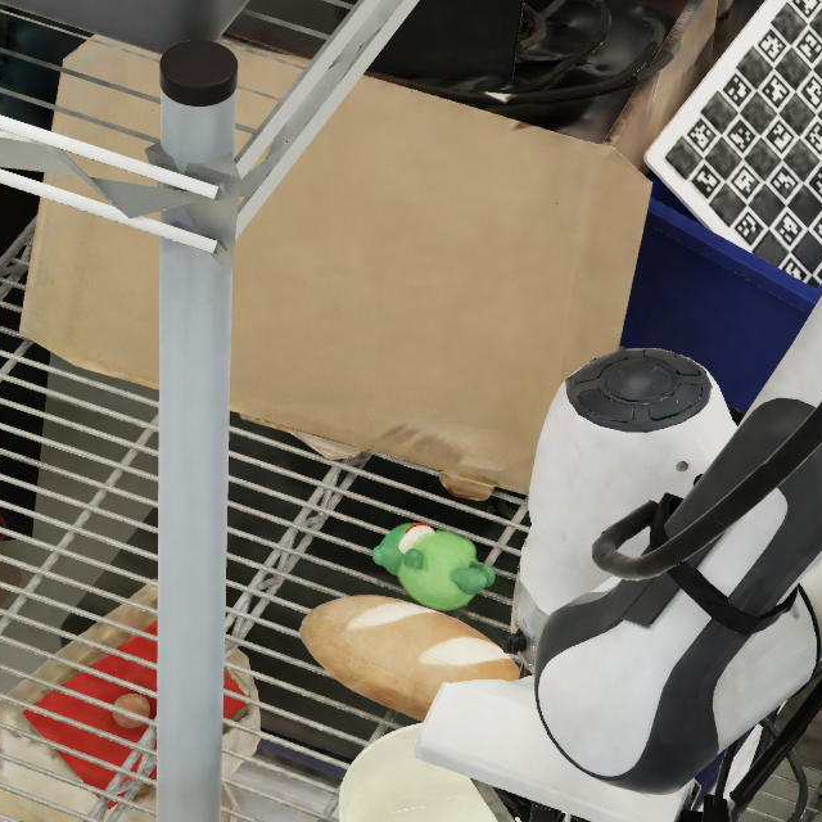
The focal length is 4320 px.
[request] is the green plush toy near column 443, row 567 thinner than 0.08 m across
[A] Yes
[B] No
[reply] A
